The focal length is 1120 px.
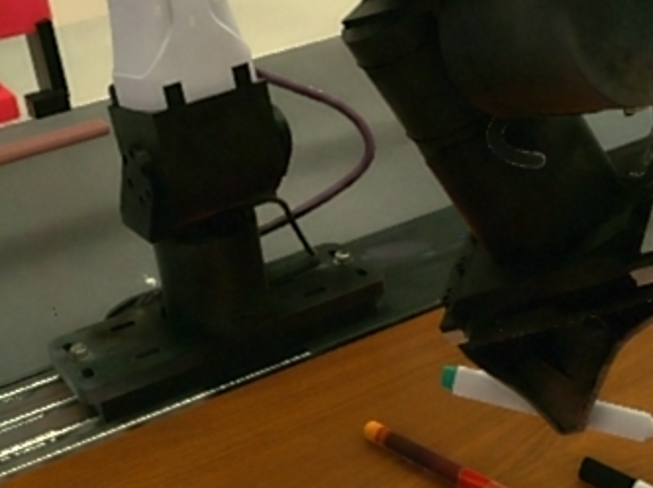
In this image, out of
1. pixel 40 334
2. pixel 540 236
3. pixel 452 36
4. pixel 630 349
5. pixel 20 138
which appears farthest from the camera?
pixel 20 138

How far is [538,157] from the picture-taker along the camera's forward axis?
0.382 m

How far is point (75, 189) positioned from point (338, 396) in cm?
40.9

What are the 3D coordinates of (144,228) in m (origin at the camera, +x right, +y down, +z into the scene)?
(-0.099, -0.008, 0.616)

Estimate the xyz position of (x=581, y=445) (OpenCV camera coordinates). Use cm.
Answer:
(12.7, 10.1, 55.3)

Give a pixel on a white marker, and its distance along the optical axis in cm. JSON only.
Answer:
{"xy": [640, 430], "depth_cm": 48.0}

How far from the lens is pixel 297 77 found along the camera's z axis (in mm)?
1152

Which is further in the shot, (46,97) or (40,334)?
(46,97)

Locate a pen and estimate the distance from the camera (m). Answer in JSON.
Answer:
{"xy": [414, 451], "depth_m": 0.551}

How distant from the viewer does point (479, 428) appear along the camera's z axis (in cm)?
57.8

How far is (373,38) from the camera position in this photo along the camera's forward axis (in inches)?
14.81

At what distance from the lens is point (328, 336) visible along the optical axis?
0.678 metres

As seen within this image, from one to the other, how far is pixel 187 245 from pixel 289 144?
0.080 metres

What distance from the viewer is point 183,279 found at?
0.635m

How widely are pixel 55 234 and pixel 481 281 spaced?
0.513m

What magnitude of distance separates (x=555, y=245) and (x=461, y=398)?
0.217 m

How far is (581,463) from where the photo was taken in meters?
0.525

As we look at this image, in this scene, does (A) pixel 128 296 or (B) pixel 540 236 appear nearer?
(B) pixel 540 236

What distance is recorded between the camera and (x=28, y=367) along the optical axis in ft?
2.237
